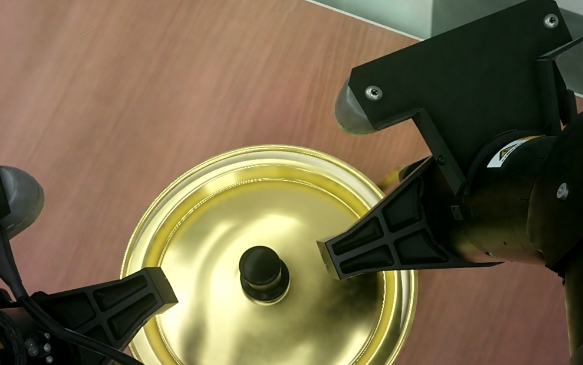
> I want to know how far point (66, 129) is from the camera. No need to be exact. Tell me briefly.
Close to 83 centimeters.
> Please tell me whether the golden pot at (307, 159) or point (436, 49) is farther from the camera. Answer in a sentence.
I think the golden pot at (307, 159).
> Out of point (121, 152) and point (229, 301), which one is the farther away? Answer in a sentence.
I'd go with point (121, 152).
